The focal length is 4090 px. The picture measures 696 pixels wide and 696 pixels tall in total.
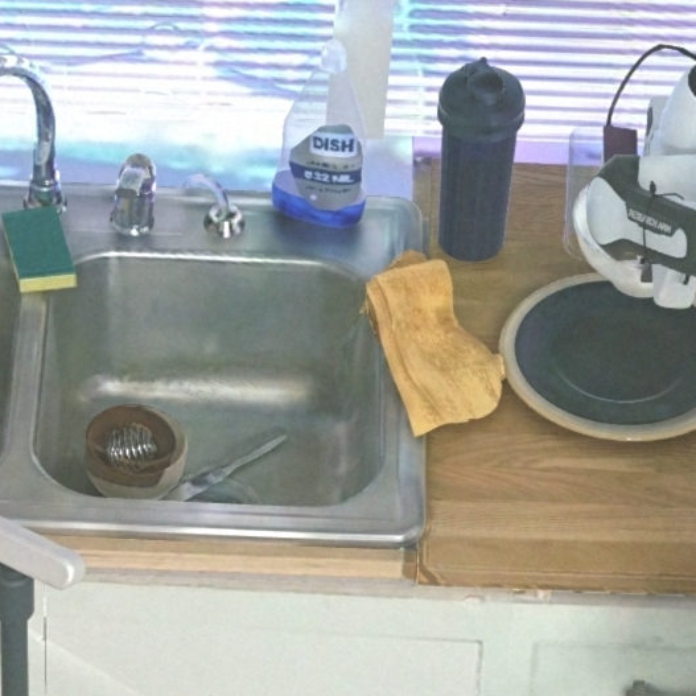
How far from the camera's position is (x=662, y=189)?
380.6 cm

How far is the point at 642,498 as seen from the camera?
4.16 meters

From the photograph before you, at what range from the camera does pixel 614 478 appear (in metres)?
4.18

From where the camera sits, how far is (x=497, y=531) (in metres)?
4.12

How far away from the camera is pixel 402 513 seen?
411.4 cm

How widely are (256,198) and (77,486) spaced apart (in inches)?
14.84

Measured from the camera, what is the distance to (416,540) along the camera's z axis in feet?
13.46

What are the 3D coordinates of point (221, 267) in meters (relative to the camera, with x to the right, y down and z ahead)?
(-0.137, -0.087, 4.417)

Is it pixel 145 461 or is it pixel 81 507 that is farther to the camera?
pixel 145 461

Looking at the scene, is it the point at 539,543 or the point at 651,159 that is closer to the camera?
the point at 651,159

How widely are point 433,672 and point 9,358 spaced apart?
2.043ft

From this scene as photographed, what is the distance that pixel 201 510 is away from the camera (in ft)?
13.47

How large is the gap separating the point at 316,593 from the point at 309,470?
1.248 feet

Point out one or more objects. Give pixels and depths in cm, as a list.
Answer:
- dark plate (661,369): 429.4 cm
- yellow cloth (420,367): 422.4 cm
- dish soap bottle (317,178): 440.6 cm
- dark shaker bottle (470,173): 433.7 cm

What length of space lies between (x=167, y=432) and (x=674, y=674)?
25.06 inches

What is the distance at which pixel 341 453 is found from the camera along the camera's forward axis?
14.609 feet

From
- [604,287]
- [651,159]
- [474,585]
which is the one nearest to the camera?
[651,159]

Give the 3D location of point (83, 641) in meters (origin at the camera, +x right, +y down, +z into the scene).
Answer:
(-0.267, 0.297, 4.128)
